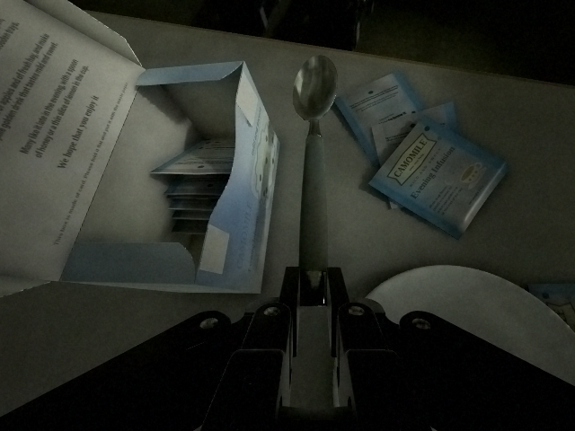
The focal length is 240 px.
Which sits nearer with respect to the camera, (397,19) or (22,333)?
(22,333)

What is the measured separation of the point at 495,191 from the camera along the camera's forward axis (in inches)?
6.50

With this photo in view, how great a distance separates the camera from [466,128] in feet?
0.610

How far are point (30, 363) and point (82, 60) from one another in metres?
0.222

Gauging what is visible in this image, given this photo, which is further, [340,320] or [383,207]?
[383,207]

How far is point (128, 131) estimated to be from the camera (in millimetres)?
152

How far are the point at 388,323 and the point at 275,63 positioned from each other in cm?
26.9

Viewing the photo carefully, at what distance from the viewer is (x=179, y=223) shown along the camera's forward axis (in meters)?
0.188

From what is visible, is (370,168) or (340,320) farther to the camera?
(370,168)

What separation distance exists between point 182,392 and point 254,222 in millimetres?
104

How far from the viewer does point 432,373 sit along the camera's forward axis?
66 millimetres

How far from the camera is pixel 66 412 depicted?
51mm

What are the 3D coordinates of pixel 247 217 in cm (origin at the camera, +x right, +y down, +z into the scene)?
(-2.3, 0.1, 15.6)

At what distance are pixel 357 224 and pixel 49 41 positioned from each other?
0.204 metres

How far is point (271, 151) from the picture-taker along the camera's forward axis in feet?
0.653

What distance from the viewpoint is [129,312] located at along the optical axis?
0.202 meters

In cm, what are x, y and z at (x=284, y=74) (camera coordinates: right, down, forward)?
(-0.1, -14.4, 25.0)
